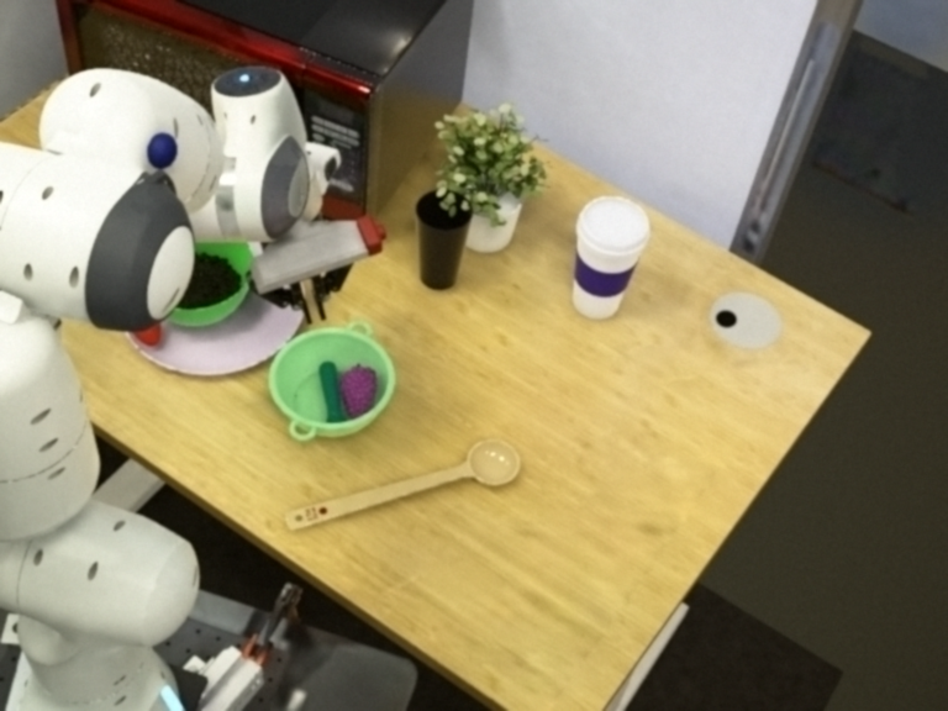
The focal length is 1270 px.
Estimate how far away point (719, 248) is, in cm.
186.7
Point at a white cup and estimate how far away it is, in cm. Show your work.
Pixel: (593, 285)
Opposite edges: (574, 275), (625, 288)
Apparent size = sqrt((625 - 574)**2 + (288 - 275)**2) = 53 px
Physical size ~ 7.2 cm
Distance from the camera = focal length * physical size / apparent size = 1270 * 7.2 / 53 = 172.5 cm
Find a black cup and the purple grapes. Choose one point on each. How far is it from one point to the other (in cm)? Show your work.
Black cup: at (431, 222), depth ~ 174.4 cm
Purple grapes: at (356, 390), depth ~ 161.6 cm
Difference in the image plane ~ 24.5 cm
Depth difference = 174.4 - 161.6 = 12.8 cm
Straight-line distance = sqrt(difference in the image plane**2 + depth difference**2) = sqrt(24.5**2 + 12.8**2) = 27.6 cm
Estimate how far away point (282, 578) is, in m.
2.372
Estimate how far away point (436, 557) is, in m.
1.522
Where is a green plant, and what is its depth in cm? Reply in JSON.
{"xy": [489, 228], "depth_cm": 177.4}
